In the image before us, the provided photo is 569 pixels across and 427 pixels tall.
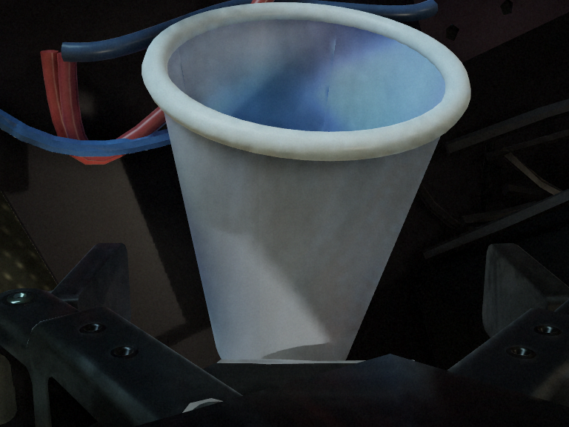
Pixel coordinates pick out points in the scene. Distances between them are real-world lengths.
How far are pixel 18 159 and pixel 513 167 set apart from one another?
0.667 ft

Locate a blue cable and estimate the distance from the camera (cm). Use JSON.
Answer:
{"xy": [32, 136], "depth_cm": 20.1}

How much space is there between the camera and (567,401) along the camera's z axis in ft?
0.250

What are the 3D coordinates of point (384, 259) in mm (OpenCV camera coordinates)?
(29, 13, 188)

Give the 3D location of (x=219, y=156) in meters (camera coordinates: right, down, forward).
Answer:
(-0.015, -0.014, 0.151)

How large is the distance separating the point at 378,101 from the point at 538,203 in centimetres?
10.0

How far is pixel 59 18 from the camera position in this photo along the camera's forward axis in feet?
0.665

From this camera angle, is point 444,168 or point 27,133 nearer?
point 27,133

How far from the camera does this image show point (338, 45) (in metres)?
0.206

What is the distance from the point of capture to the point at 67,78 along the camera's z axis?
0.653 ft

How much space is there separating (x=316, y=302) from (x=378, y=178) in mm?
47

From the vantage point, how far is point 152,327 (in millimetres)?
245

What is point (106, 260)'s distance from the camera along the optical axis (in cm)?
13.8

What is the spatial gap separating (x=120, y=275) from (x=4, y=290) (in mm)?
858

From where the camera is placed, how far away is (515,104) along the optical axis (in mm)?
275

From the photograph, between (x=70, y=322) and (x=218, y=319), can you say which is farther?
(x=218, y=319)

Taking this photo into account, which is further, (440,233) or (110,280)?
(440,233)

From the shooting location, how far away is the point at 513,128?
25.9 cm

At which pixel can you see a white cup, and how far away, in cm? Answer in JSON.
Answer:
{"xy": [315, 236], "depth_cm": 16.3}
